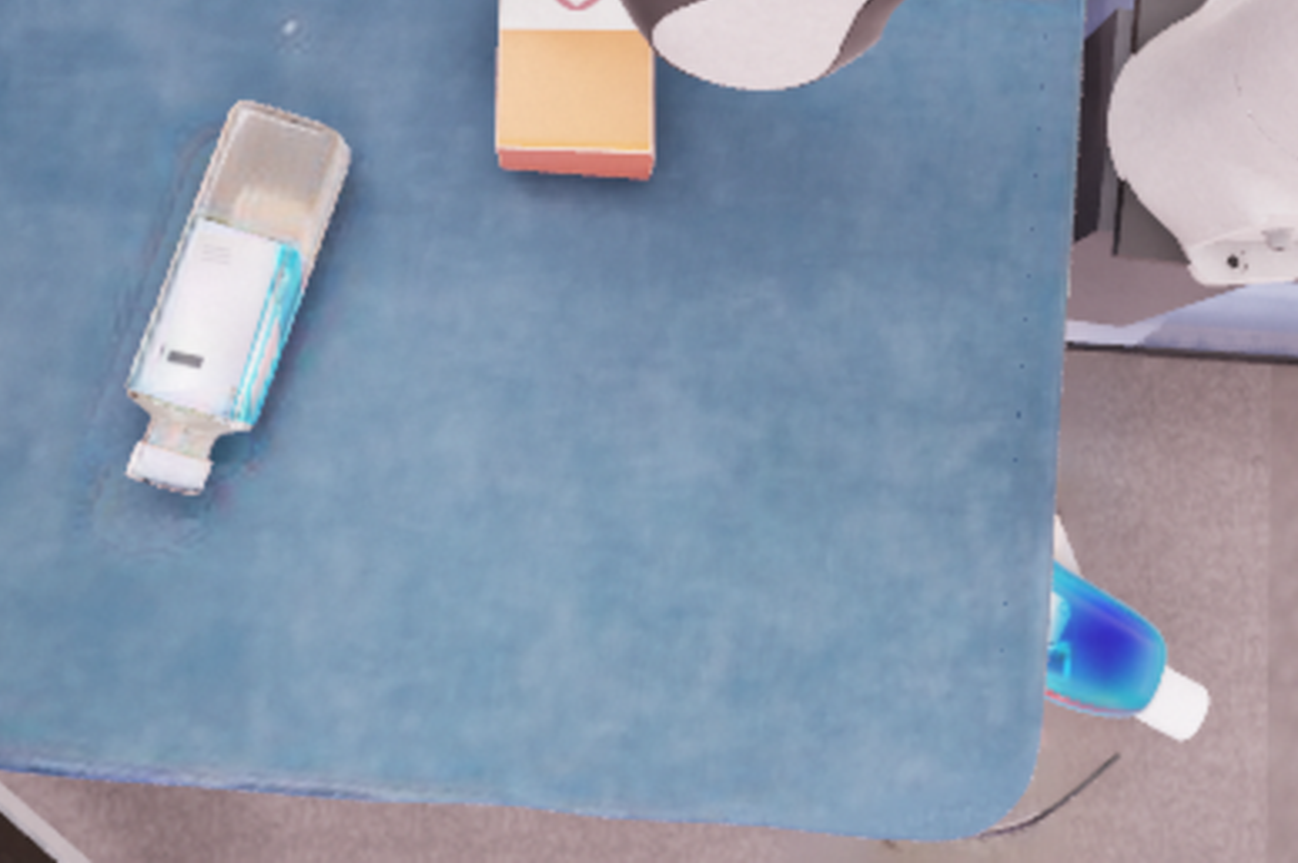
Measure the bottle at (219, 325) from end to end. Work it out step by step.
Actual span ≈ 18.4 cm
Edges: (172, 451), (298, 117)
Span in pixels = √((298 - 172)² + (451 - 117)²) = 357 px
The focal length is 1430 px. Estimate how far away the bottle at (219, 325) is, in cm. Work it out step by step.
Distance from the camera = focal length · actual span / span in pixels = 1430 · 18.4 / 357 = 73.7 cm
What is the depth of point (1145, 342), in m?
1.400
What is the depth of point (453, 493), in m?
0.793
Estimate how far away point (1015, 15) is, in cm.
86.7
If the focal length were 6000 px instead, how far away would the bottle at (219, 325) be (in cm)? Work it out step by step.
Distance from the camera = focal length · actual span / span in pixels = 6000 · 18.4 / 357 = 309.2 cm
